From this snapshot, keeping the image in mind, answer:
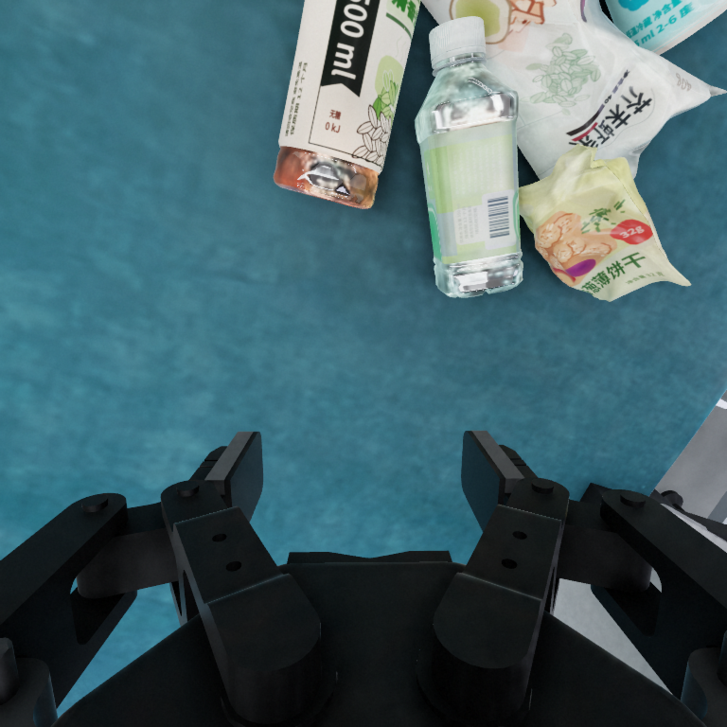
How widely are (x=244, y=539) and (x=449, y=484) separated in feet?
1.161

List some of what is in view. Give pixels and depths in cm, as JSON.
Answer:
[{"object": "clear bottle", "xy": [484, 203], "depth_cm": 28.2}, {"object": "tea drink bottle", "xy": [320, 153], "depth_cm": 26.1}, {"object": "yellow snack bag", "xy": [582, 205], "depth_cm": 27.1}]

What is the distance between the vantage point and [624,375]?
380 mm

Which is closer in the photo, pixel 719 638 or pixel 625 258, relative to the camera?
pixel 719 638

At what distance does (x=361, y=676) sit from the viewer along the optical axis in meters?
0.061

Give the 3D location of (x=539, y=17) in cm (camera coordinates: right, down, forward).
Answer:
(9.9, -19.5, 25.6)

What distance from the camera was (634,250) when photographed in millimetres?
269

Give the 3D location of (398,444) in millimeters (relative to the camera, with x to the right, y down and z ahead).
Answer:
(31, 71, 397)

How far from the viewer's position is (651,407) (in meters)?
0.390

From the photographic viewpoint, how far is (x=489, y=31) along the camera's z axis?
0.896 ft

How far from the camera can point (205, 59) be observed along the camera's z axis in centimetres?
30.1

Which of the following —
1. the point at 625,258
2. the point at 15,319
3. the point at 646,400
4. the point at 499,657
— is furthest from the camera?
the point at 646,400

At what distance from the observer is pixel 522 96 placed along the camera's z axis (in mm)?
286

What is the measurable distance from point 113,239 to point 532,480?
1.124 ft

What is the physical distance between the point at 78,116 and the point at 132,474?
11.11 inches

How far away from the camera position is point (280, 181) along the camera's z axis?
276 mm

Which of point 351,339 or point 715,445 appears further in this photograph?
point 715,445

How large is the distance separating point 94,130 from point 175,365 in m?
0.176
